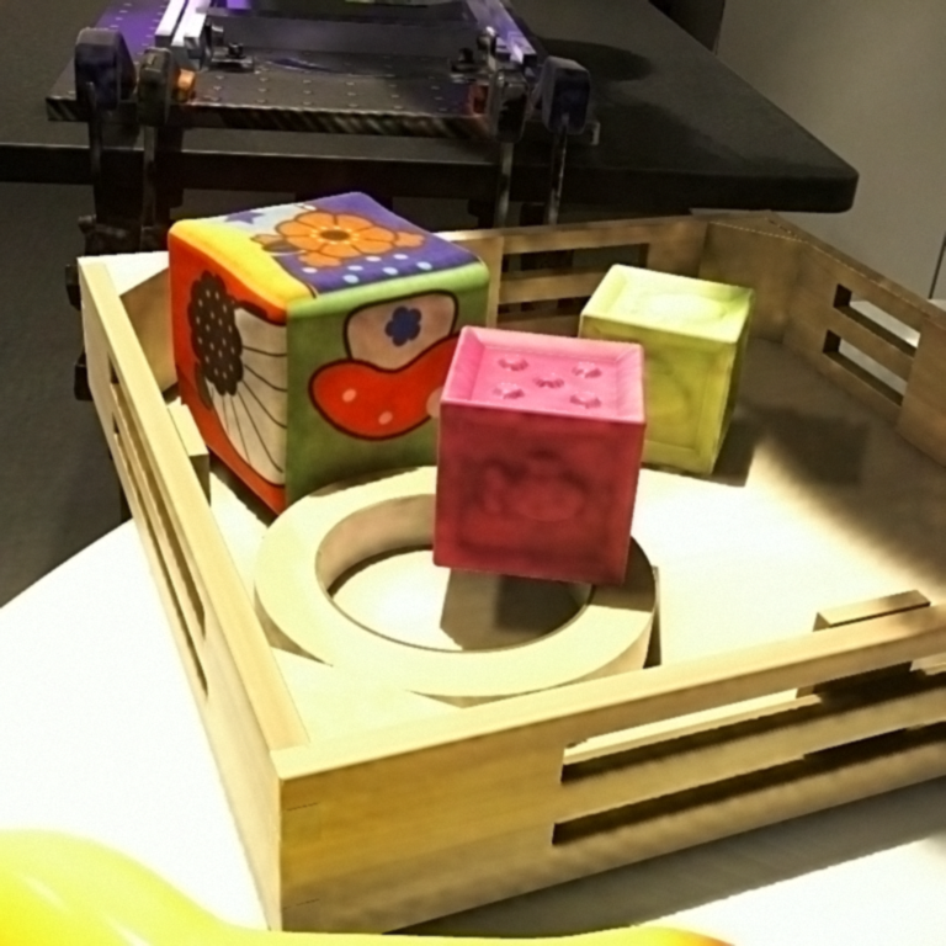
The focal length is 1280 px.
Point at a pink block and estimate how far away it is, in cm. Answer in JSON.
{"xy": [574, 435], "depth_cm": 33.7}
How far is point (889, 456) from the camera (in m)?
0.474
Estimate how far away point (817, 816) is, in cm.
31.8
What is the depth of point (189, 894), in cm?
28.4
